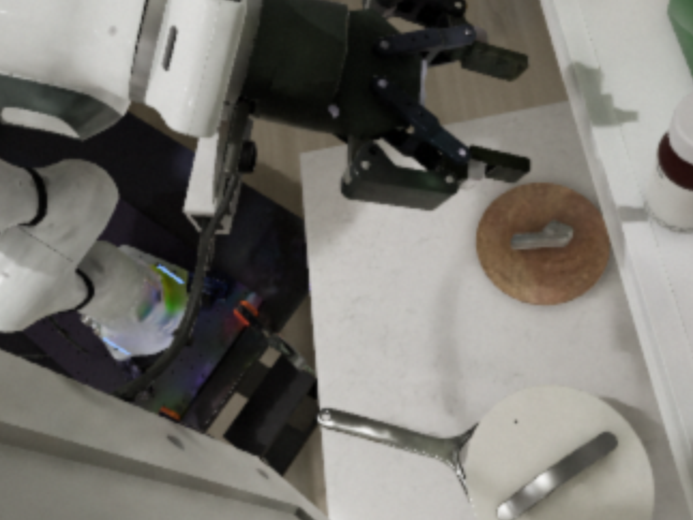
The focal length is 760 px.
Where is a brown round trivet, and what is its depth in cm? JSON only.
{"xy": [554, 273], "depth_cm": 105.9}
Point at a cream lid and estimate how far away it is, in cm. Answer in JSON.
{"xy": [588, 488], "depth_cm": 83.5}
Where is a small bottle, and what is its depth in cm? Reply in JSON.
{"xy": [689, 198], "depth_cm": 46.6}
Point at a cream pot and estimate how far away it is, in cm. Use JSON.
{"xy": [421, 445], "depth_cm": 90.1}
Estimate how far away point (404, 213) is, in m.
1.16
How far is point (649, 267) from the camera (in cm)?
50.7
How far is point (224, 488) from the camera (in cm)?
34.1
